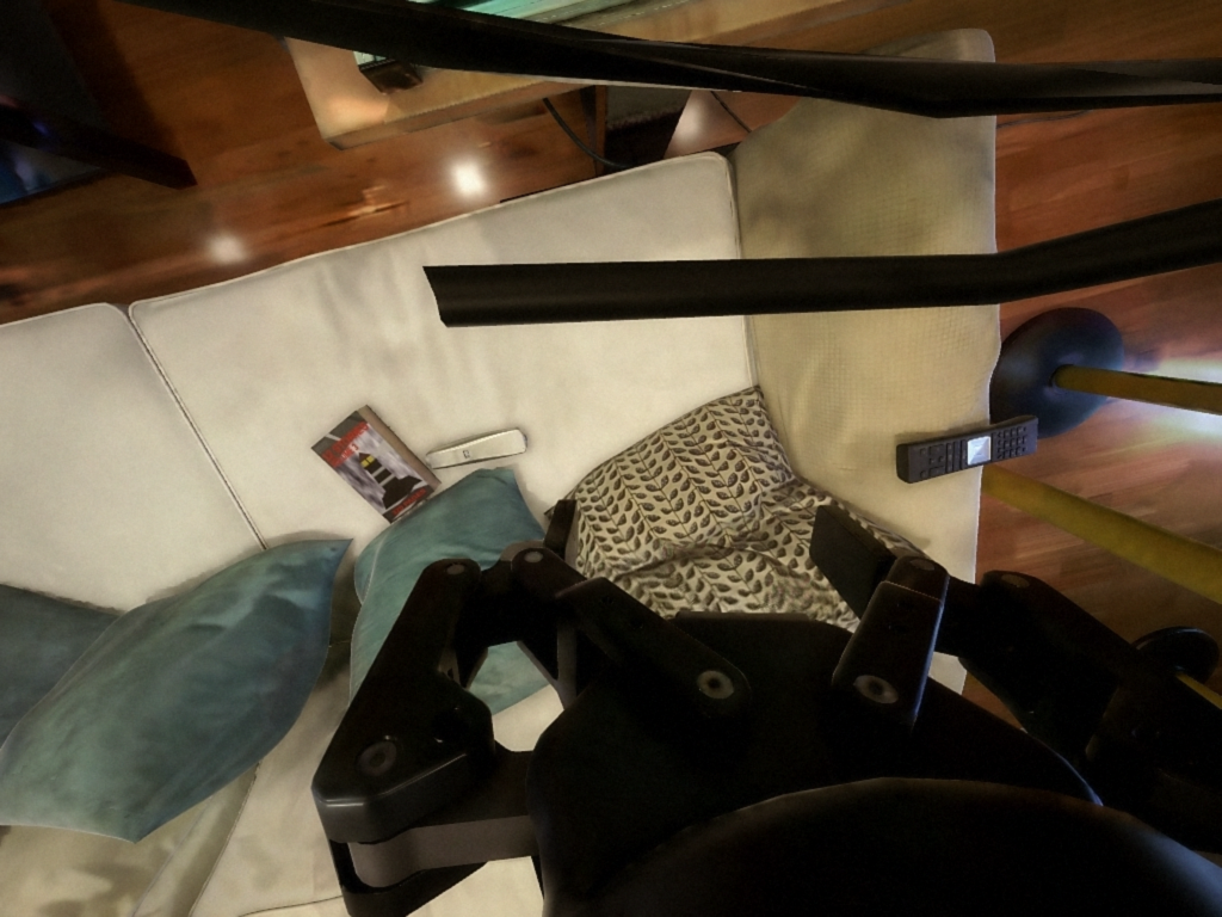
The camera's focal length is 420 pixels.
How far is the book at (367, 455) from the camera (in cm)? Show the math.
True size ~ 17.2 cm
Edges: (337, 425), (417, 505)
Size in pixels = sqrt((417 - 337)**2 + (505 - 425)**2) = 113 px
Depth = focal length * true size / size in pixels = 420 * 17.2 / 113 = 63.9 cm
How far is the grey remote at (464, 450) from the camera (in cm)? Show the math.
True size ~ 17.0 cm
Edges: (424, 458), (527, 438)
Size in pixels = sqrt((527 - 424)**2 + (458 - 438)**2) = 105 px
Depth = focal length * true size / size in pixels = 420 * 17.0 / 105 = 68.0 cm
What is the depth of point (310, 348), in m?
0.644
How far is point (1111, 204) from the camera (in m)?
1.055
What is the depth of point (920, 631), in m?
0.081
